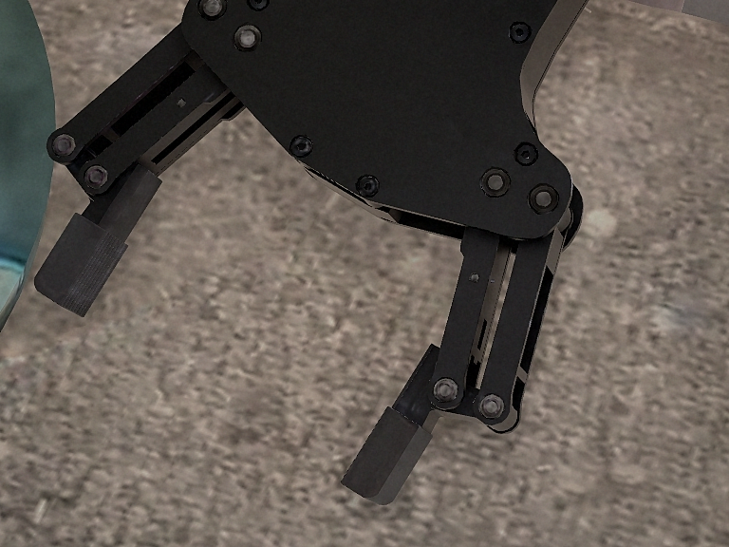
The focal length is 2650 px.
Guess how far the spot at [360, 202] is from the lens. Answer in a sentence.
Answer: I'd estimate 54.9 cm.
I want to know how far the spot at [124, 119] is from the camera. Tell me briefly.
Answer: Maybe 56.5 cm.
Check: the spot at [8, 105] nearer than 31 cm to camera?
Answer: No
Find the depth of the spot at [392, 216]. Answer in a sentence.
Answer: I'd say 54.7 cm.
